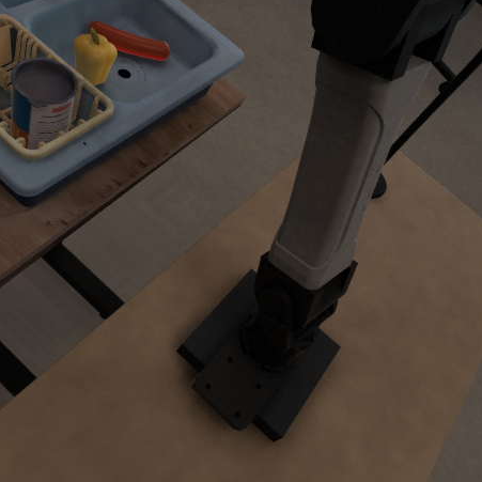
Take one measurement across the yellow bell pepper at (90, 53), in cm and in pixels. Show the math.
Actual size ≈ 5.4 cm
Endpoints: (74, 40), (109, 70)
Size in the image = √((109 - 74)² + (70 - 40)²) = 46 px
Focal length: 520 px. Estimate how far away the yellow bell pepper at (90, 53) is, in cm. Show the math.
Depth = focal length × actual size / size in the image = 520 × 5.4 / 46 = 61.0 cm
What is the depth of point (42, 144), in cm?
52.1
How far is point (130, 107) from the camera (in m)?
0.597
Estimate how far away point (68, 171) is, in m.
0.528
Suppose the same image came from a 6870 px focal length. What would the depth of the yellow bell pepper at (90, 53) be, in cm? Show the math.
Depth = focal length × actual size / size in the image = 6870 × 5.4 / 46 = 806.5 cm
